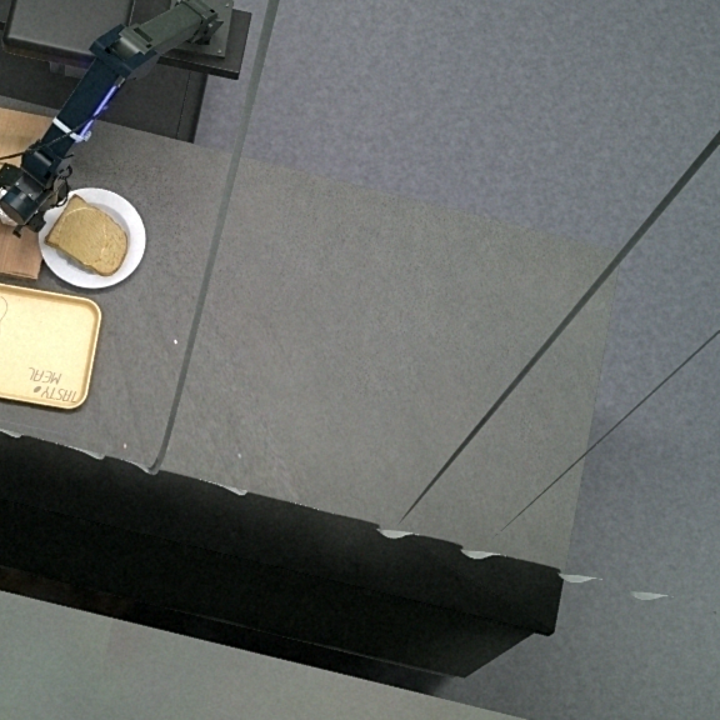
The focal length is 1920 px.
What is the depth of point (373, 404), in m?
3.647
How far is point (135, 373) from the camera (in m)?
3.619
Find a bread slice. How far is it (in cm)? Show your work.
Pixel: (90, 243)
Opposite edges: (58, 217), (124, 259)
Span in pixels = √((124 - 58)² + (259 - 217)²) = 78 px
Physical span ≈ 15.0 cm
Distance = focal length · physical span / span in pixels = 1920 · 15.0 / 78 = 369.2 cm
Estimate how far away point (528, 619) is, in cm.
355.4
